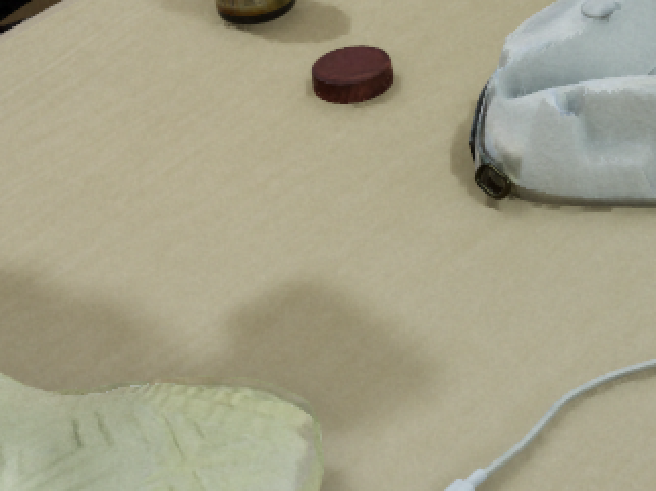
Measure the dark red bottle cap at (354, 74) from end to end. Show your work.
Real size ≈ 4.0 cm
Endpoints: (312, 74), (393, 74)
Size in pixels = 393 - 312 = 81 px
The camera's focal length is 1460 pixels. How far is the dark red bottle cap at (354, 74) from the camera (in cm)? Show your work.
Depth = focal length × real size / size in pixels = 1460 × 4.0 / 81 = 72.1 cm
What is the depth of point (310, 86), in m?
0.742
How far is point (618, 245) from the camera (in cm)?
59.0
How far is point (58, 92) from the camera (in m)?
0.787
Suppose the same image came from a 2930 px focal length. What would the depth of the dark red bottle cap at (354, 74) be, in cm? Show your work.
Depth = focal length × real size / size in pixels = 2930 × 4.0 / 81 = 144.7 cm
